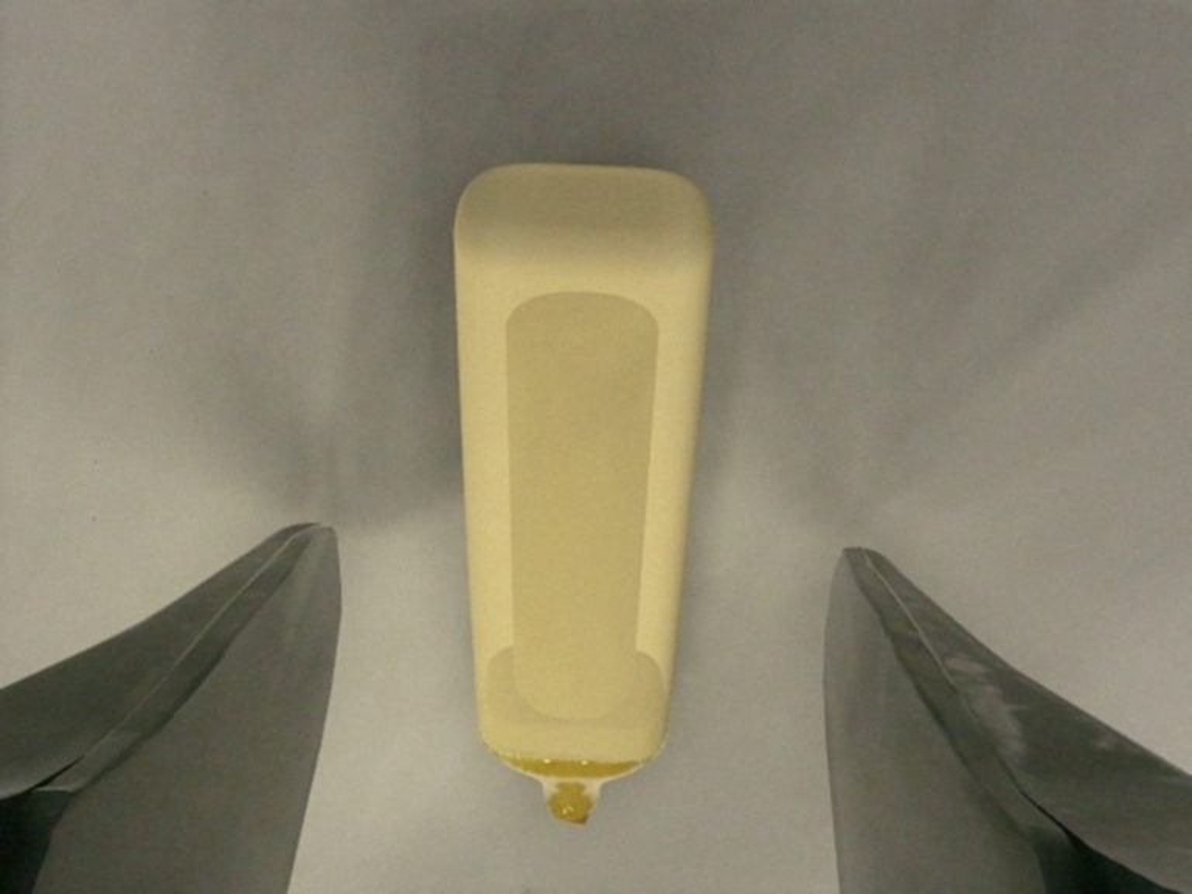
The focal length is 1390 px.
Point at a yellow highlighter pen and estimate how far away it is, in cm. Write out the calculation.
Position in the image: (564, 616)
Endpoints: (464, 495), (691, 495)
Apparent span = 691 - 464 = 227 px
Physical span ≈ 2.2 cm
Distance from the camera = focal length × physical span / apparent span = 1390 × 2.2 / 227 = 13.5 cm
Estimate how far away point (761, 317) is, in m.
0.13
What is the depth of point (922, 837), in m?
0.10
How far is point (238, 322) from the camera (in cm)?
13.7
